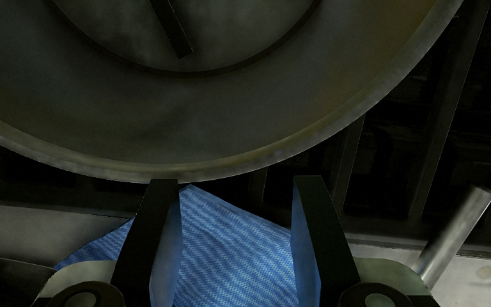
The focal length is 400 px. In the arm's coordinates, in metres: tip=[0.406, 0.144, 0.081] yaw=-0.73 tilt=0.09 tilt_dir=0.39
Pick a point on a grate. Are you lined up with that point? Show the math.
Grate: pixel (444, 104)
Spot straight below the gripper: (236, 173)
Error right in the picture: about 0.120 m
Error up in the picture: about -0.002 m
Picture right, in the arm's axes = (cos(yaw), sin(yaw)) = (cos(-0.73), sin(-0.73)) = (0.745, -0.667)
Picture up, in the arm's axes = (-sin(yaw), cos(yaw)) = (0.667, 0.745)
Move = error right * picture right + error up * picture up = 0.120 * (0.745, -0.667) + (-0.002) * (0.667, 0.745) = (0.088, -0.082) m
Goal = tip + move = (0.406, 0.144) + (0.088, -0.082) = (0.494, 0.062) m
Length of the move = sqrt(0.088^2 + (-0.082)^2) = 0.120 m
Lined up (within 0.02 m)? 0.120 >= 0.02, so no
